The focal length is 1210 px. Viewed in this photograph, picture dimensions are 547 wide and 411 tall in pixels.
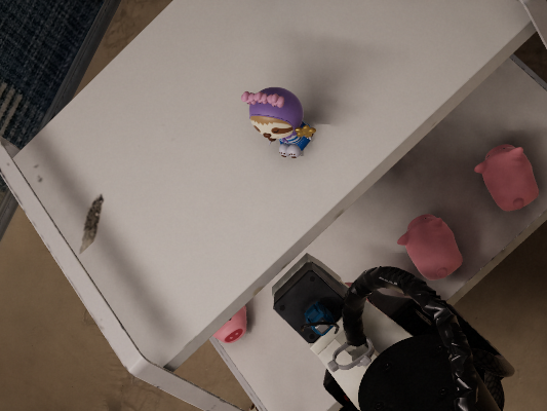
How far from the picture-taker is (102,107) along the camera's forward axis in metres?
0.758

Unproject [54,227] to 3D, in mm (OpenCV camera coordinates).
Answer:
(-127, 13, 704)

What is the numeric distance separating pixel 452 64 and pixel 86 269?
9.58 inches

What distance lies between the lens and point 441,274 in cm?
77.3

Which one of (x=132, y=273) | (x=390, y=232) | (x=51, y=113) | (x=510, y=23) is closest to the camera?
(x=510, y=23)

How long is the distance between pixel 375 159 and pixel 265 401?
241 millimetres

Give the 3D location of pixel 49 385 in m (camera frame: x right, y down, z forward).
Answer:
(-0.207, 0.167, 1.121)

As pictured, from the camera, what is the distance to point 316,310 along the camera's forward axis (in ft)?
2.081

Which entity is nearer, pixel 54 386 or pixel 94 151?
pixel 94 151

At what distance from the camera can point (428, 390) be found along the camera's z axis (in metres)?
0.571

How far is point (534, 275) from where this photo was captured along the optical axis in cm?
94.5

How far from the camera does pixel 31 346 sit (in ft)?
3.768

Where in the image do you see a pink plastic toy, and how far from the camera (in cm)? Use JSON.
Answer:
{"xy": [422, 249], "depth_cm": 78.3}

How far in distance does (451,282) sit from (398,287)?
9.42 inches

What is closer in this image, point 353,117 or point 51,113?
point 353,117

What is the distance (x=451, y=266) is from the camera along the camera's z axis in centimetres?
77.7

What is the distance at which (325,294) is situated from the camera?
2.122 ft

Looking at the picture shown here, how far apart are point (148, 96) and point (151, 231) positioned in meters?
0.092
